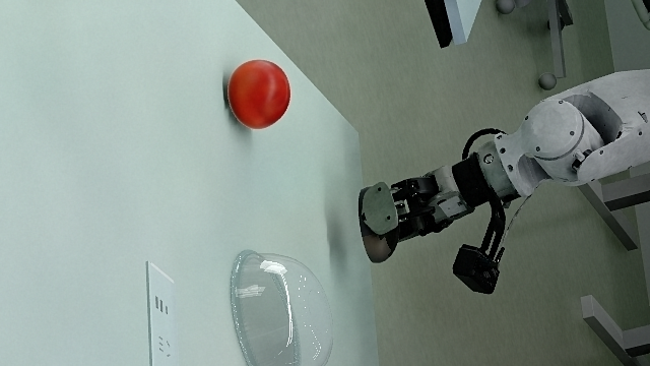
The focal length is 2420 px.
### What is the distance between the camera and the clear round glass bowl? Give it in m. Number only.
2.59

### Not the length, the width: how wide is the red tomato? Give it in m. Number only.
0.07

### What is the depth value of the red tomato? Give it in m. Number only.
2.70

